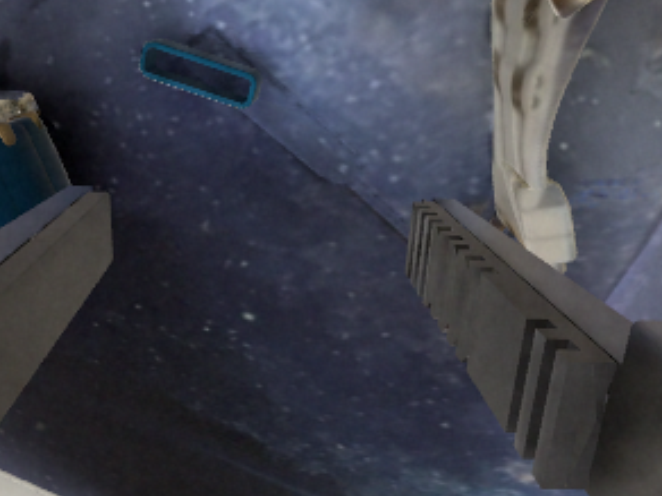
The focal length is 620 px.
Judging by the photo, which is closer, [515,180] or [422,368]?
[515,180]

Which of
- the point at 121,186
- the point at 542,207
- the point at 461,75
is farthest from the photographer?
the point at 121,186

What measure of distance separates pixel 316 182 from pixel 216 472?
11.7 centimetres

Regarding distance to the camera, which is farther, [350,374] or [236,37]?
[350,374]

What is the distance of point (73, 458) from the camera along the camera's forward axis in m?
0.225

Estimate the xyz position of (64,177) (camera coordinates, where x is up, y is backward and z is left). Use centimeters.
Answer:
(1.8, -15.3, 6.8)

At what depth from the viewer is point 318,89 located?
162mm

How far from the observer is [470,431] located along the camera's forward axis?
0.200 metres

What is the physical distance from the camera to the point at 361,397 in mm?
199

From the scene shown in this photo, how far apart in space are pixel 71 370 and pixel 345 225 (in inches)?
4.40

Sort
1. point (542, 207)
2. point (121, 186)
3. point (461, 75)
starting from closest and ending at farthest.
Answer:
1. point (542, 207)
2. point (461, 75)
3. point (121, 186)

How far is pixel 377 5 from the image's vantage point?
0.153 meters

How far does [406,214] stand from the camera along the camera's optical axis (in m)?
0.173

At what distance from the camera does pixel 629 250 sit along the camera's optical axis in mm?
171

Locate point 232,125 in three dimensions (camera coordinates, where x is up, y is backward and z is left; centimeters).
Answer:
(3.4, -16.8, 2.7)

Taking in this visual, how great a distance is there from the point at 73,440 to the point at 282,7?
0.558 ft

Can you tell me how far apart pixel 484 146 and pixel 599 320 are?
4.43 inches

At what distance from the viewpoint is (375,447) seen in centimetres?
20.7

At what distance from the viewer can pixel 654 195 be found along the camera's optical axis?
16.4 centimetres

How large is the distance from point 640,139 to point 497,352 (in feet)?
0.391

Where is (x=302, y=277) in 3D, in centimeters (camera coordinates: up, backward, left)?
(-0.9, -18.4, 0.9)

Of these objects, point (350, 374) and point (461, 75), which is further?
point (350, 374)

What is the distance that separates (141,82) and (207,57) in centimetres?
2.4
